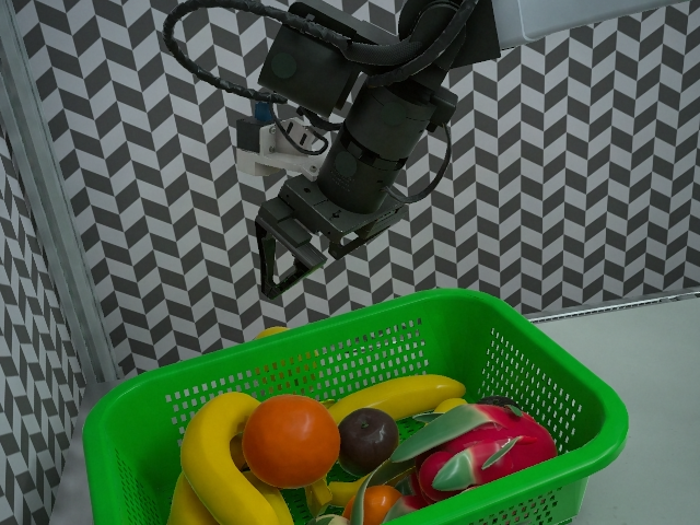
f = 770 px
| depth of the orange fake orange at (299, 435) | 56.6 centimeters |
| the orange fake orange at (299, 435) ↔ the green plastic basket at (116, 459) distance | 14.0 centimeters |
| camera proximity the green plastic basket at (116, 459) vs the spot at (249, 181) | The green plastic basket at (116, 459) |
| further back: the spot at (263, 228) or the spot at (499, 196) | The spot at (499, 196) |
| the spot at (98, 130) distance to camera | 75.5 centimeters |
